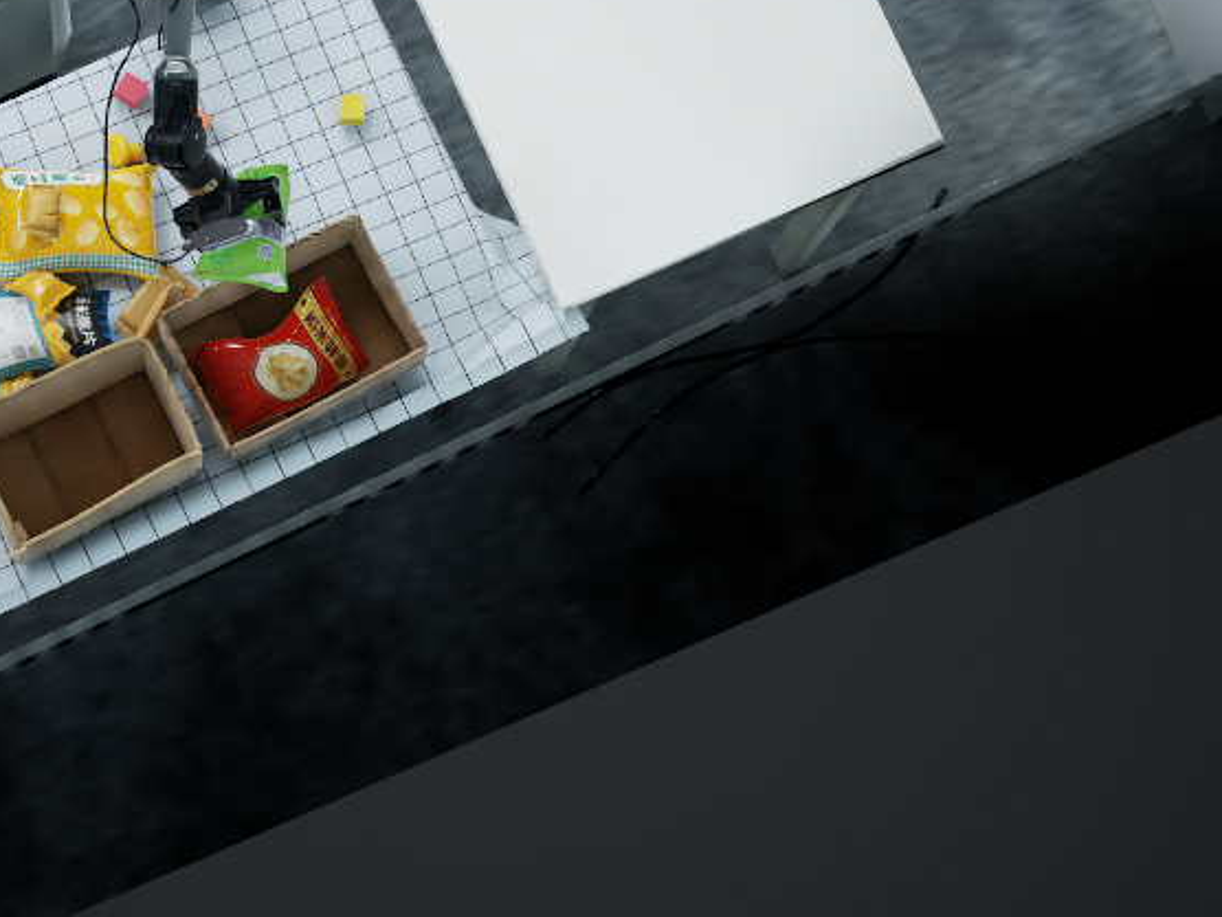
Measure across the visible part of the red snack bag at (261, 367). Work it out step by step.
Physical size ≈ 20.4 cm
Opposite edges: (213, 393), (344, 323)
Size in the image = sqrt((344 - 213)^2 + (393 - 323)^2) = 149 px
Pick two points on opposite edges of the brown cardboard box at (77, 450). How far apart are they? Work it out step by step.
Physical size ≈ 21.3 cm
Opposite edges: (40, 376), (111, 518)
Size in the image = sqrt((111 - 40)^2 + (518 - 376)^2) = 159 px
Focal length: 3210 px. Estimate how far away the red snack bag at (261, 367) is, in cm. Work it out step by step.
Depth = focal length * physical size / size in the image = 3210 * 20.4 / 149 = 439.5 cm
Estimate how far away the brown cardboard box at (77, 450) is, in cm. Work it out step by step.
Depth = focal length * physical size / size in the image = 3210 * 21.3 / 159 = 430.0 cm
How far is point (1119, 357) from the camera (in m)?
5.354
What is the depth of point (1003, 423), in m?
5.316
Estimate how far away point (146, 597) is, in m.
5.071
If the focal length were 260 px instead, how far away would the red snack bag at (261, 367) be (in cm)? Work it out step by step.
Depth = focal length * physical size / size in the image = 260 * 20.4 / 149 = 35.6 cm
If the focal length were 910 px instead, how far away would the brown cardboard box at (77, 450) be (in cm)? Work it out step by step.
Depth = focal length * physical size / size in the image = 910 * 21.3 / 159 = 121.9 cm
